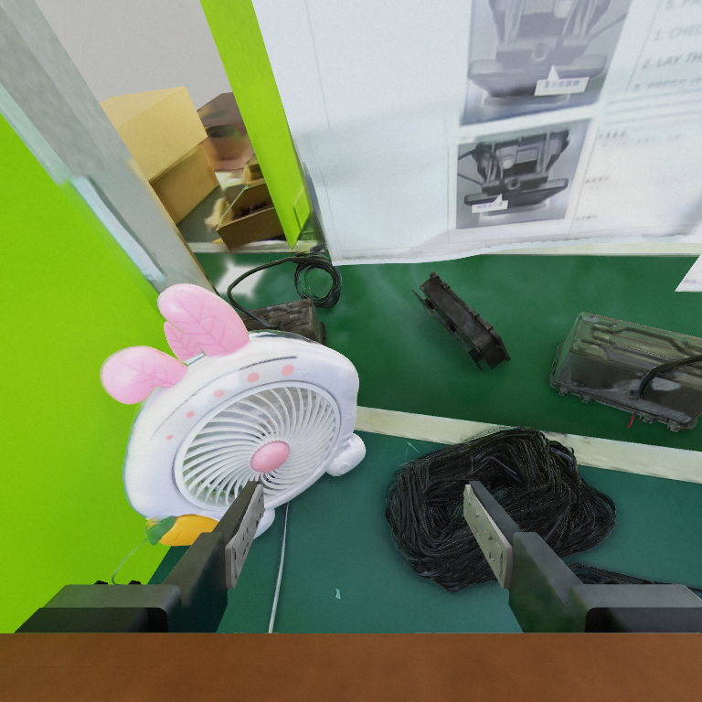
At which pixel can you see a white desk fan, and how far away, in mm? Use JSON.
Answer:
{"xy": [305, 390], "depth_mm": 405}

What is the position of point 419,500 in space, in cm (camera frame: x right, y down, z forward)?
(8.1, 17.7, 40.5)

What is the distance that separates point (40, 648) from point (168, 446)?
0.904 feet

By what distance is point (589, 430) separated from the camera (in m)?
0.474

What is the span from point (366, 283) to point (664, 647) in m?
0.713

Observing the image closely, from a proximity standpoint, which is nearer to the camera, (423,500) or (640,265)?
(423,500)

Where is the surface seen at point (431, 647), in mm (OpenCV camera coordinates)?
(15, 53, 61)

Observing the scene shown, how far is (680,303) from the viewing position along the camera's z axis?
1.892 feet

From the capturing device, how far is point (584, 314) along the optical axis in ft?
1.633

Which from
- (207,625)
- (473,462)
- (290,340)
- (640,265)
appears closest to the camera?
(207,625)

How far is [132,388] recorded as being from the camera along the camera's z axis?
0.277m

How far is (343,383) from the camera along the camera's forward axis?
38.8 cm

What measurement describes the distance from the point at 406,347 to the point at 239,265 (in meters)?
0.508

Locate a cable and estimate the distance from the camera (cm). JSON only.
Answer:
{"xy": [272, 616], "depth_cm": 39.7}

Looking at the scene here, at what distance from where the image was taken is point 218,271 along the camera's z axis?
0.871 m

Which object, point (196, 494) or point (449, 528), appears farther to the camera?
point (449, 528)

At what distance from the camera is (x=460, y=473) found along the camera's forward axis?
42.5 centimetres

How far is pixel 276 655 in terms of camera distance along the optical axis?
6.0 cm

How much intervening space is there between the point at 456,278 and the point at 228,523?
0.678 metres
